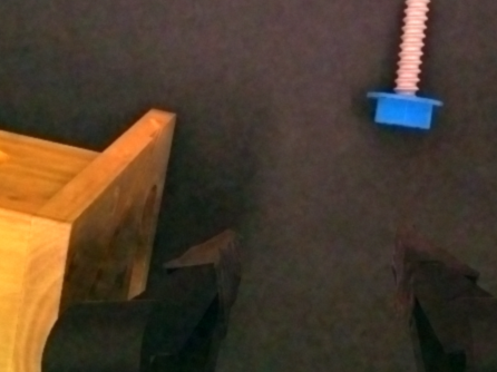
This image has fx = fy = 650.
<question>Estimate the straight-line distance from the gripper tips to the surface at (261, 116).
a) 0.061 metres
b) 0.032 metres
c) 0.118 metres</question>
<answer>c</answer>
<question>How far must the end effector travel sideways and vertically to aim directly at the blue headed bolt?
a) 0.040 metres right, 0.020 metres up
b) 0.040 metres left, 0.020 metres up</question>
<answer>a</answer>
<question>From the wrist camera, does the surface at (21, 70) show up left or right of the gripper?
a) right
b) left</question>
<answer>b</answer>
<question>camera image wise should i go up or down to be aiming at the surface at (21, 70)
a) down
b) up</question>
<answer>b</answer>
<question>Measured only along the gripper's pointing direction, how far away from the fingertips is the surface at (21, 70)?
a) 0.190 metres
b) 0.118 metres</question>
<answer>b</answer>
<question>In the direction the gripper is pointing, how far off is the blue headed bolt?
a) 0.172 metres
b) 0.084 metres</question>
<answer>b</answer>
